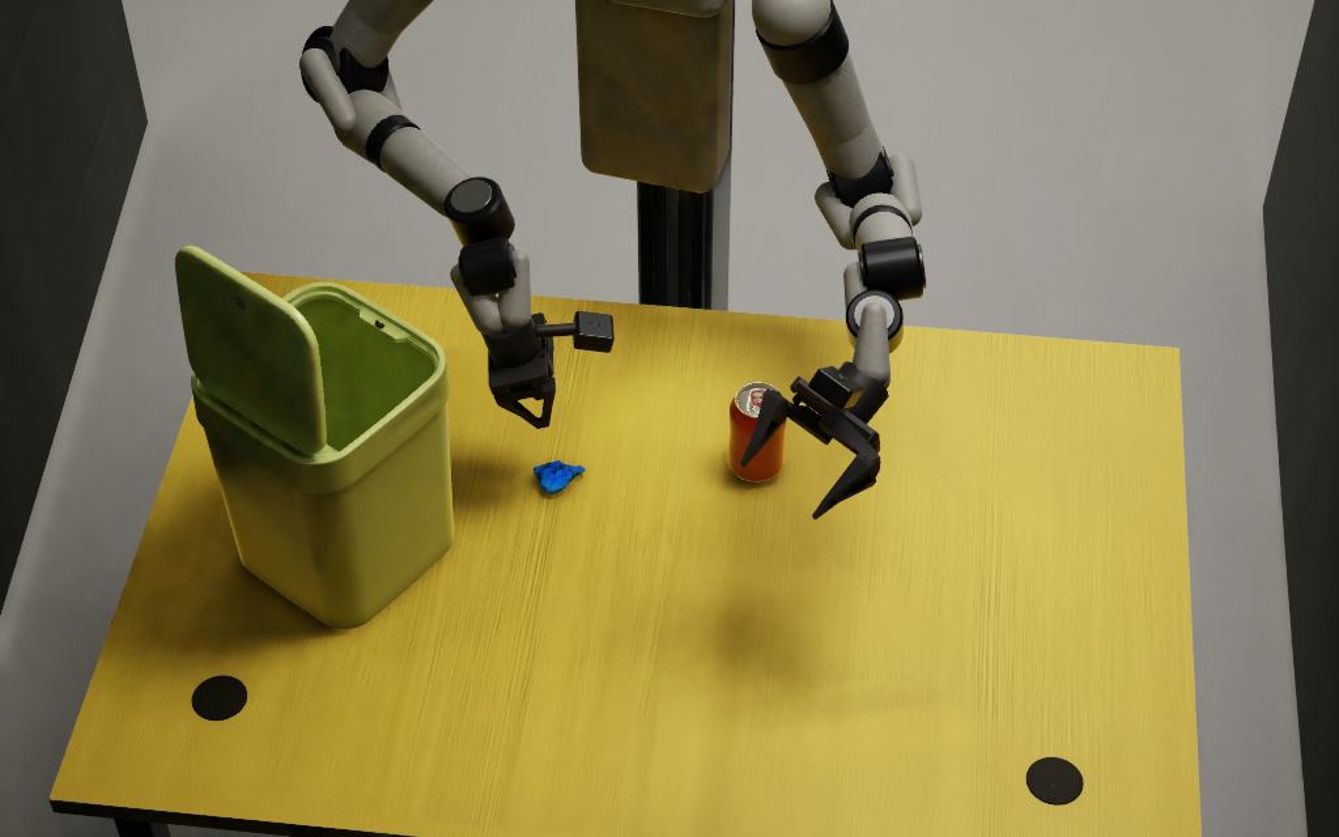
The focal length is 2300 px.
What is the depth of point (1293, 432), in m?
3.552
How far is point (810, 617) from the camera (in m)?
2.533
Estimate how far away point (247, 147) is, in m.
4.221
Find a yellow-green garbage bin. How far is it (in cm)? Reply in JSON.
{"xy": [370, 402], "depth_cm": 258.3}
